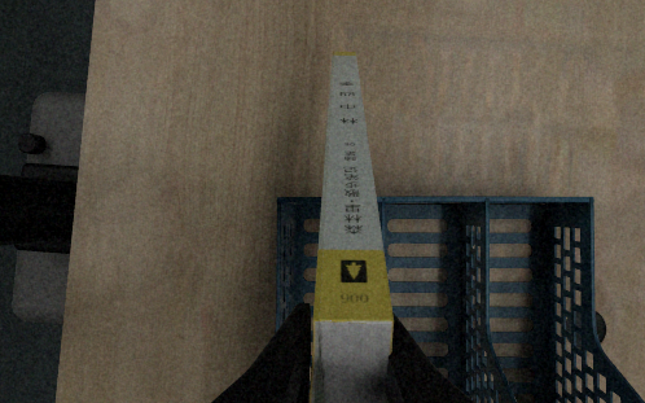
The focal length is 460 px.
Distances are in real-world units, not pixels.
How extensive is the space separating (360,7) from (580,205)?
0.919 ft

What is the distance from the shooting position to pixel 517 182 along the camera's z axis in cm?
44.2

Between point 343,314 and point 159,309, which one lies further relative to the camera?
point 159,309

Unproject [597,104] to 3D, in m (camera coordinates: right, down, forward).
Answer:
(0.274, -0.097, 0.438)

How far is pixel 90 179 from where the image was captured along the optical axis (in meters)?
0.47

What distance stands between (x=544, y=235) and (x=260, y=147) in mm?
293

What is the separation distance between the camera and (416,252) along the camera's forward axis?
44.8 cm

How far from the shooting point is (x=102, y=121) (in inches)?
18.66

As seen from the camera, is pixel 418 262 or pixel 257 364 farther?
pixel 418 262

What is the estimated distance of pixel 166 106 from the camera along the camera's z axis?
469 millimetres

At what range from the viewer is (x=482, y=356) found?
1.200 feet

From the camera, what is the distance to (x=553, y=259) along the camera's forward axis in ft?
1.37

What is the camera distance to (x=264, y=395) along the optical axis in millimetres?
70

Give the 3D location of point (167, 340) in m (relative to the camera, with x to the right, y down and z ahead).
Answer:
(-0.151, 0.136, 0.464)

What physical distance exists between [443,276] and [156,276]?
28.4 centimetres

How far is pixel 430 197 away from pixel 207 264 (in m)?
0.23

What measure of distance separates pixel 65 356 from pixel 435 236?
1.257 ft

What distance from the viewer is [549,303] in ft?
1.40

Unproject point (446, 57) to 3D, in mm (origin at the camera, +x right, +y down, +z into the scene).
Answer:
(124, -144, 450)

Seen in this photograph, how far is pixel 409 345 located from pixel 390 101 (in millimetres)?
392
